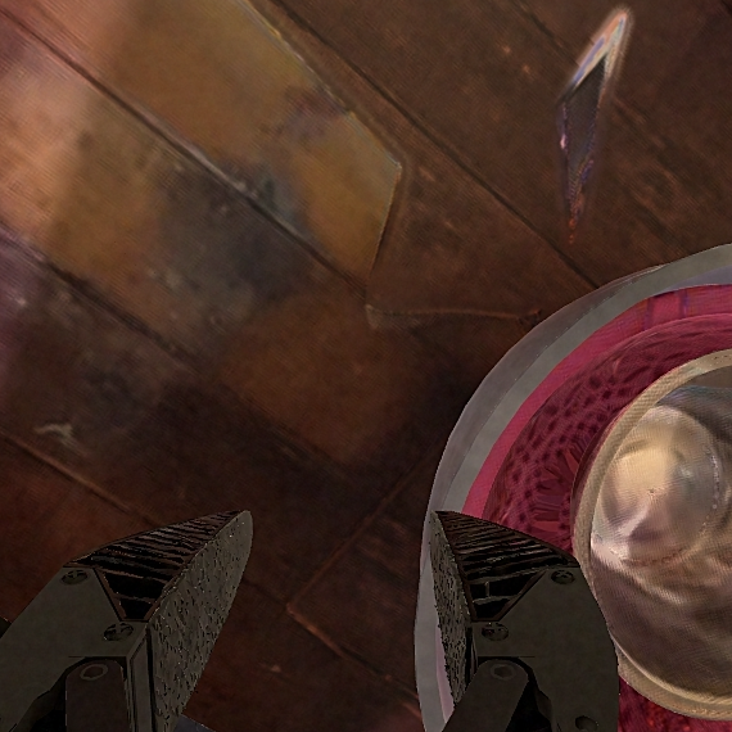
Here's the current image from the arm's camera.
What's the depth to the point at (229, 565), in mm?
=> Around 172 mm.
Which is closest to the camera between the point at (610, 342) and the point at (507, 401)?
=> The point at (507, 401).
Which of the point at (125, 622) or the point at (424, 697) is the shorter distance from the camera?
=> The point at (125, 622).
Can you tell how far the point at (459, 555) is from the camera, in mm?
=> Around 148 mm.
